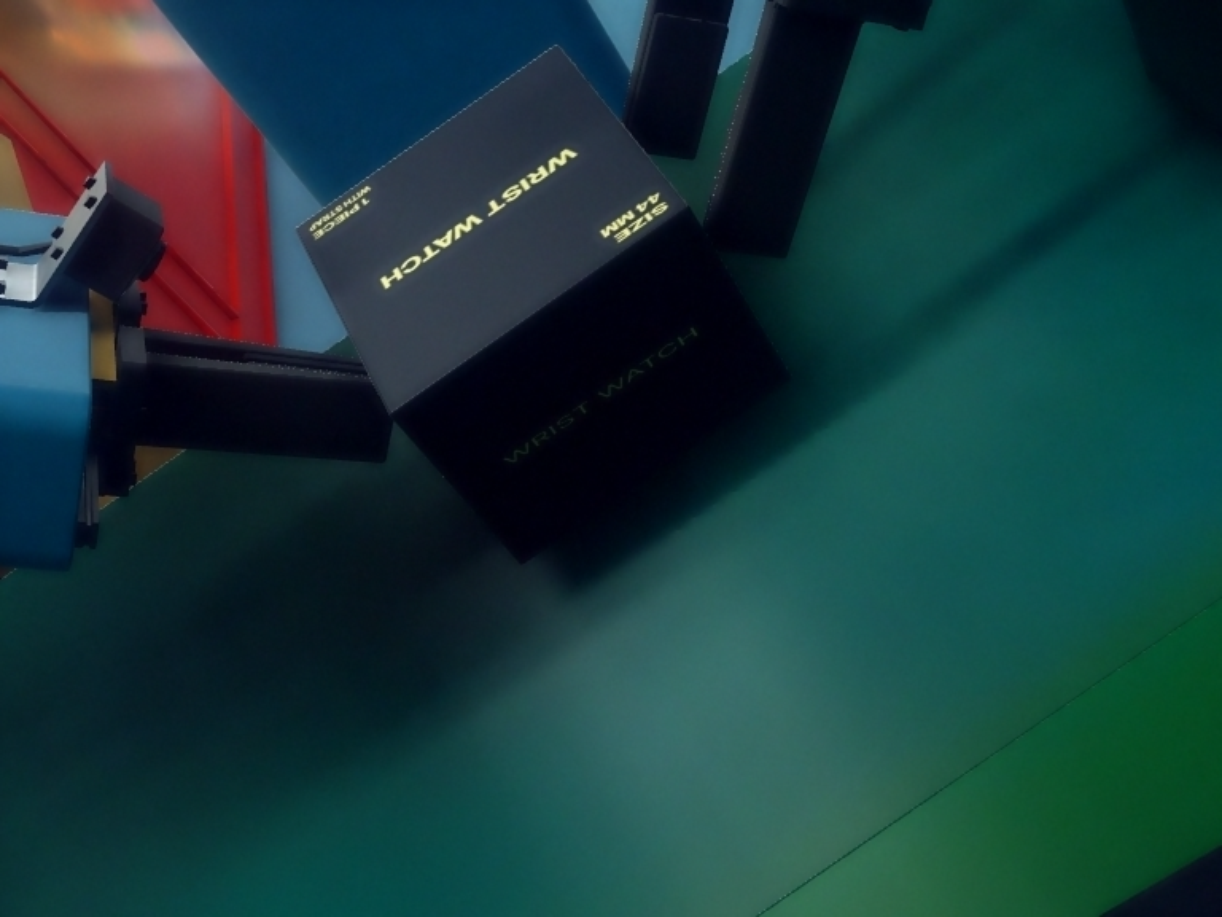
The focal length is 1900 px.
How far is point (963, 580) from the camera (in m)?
0.49
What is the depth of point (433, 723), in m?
0.54
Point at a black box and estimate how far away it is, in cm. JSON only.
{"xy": [559, 314], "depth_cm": 47.9}
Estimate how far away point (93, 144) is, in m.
1.74
